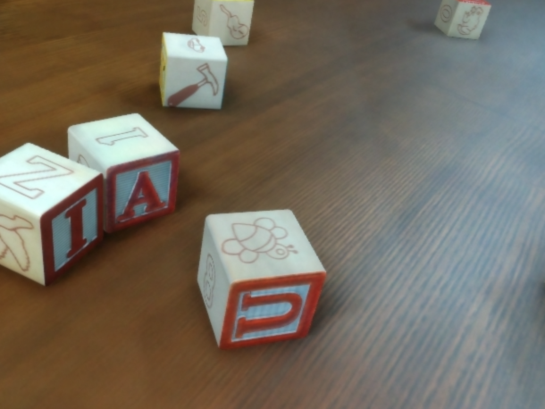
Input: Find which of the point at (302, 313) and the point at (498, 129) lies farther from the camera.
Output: Farther: the point at (498, 129)
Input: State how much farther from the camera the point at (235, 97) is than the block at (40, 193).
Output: 14.3 centimetres more distance.
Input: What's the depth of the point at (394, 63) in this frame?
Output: 40.4 centimetres or so.
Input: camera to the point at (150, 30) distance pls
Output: Somewhere near 37.3 centimetres.
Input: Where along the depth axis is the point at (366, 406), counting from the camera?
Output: It's roughly 16.6 centimetres from the lens.
